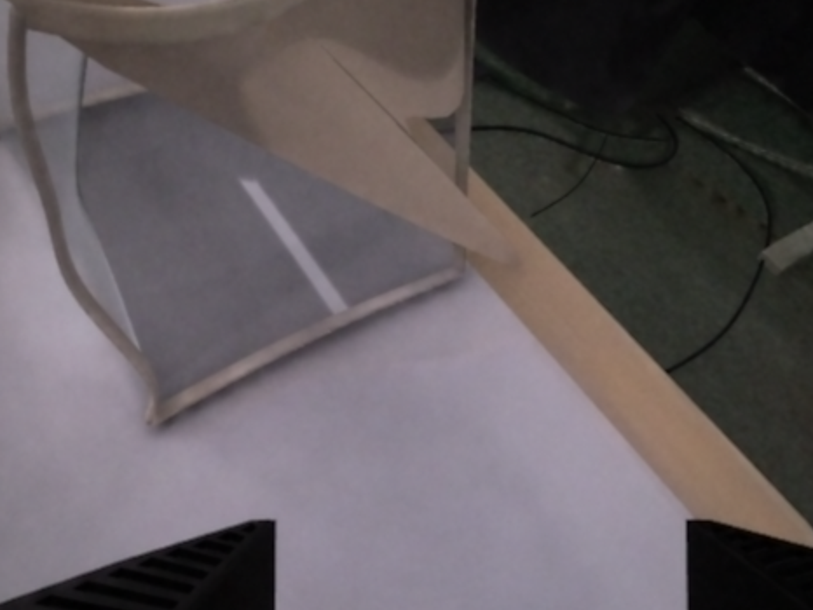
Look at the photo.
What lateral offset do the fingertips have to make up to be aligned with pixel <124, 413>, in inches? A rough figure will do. 7 in to the left
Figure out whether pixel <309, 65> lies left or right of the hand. left
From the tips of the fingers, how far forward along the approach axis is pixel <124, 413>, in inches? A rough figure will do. about 8 in
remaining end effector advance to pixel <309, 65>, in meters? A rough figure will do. about 0.11 m
